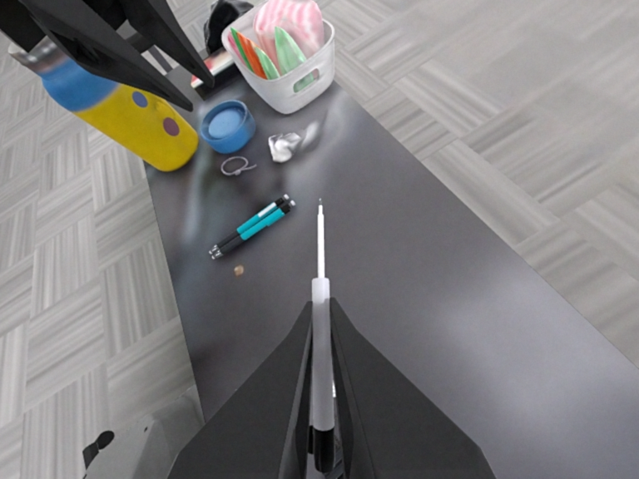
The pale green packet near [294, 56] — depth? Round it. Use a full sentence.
The depth of the pale green packet near [294, 56] is 0.28 metres.

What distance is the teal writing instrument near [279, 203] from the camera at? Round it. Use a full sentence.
The photo places the teal writing instrument near [279, 203] at a depth of 0.29 metres.

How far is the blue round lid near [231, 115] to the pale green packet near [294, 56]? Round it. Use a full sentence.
Measured in 3D, the distance from the blue round lid near [231, 115] to the pale green packet near [294, 56] is 0.14 metres.

